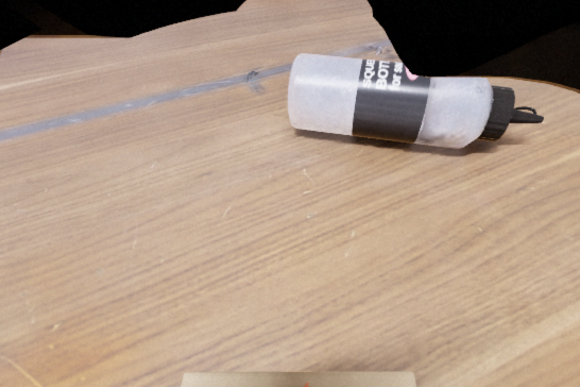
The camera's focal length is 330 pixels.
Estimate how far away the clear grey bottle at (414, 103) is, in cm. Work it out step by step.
Physical span ≈ 15.8 cm
Edges: (287, 88), (489, 113)
Span in pixels = sqrt((489 - 287)^2 + (113 - 88)^2) = 204 px
Distance from the camera = focal length * physical span / span in pixels = 330 * 15.8 / 204 = 25.6 cm
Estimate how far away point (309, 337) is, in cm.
19.5
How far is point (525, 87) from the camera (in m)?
0.361
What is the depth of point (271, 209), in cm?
25.4
